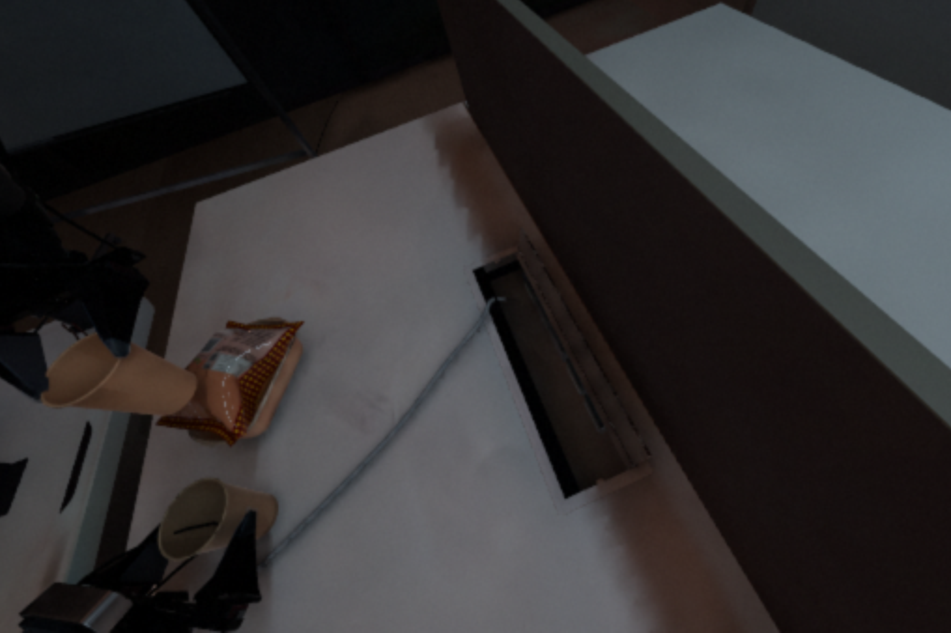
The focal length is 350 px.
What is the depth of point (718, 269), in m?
0.189
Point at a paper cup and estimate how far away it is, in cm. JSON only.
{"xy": [133, 383], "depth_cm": 35.0}
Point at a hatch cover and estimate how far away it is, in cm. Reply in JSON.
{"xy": [621, 437], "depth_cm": 42.4}
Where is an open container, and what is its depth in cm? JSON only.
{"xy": [275, 394], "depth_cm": 52.1}
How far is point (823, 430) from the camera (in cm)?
16.4
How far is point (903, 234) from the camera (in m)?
0.515
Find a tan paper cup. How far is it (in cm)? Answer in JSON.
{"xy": [232, 508], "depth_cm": 39.0}
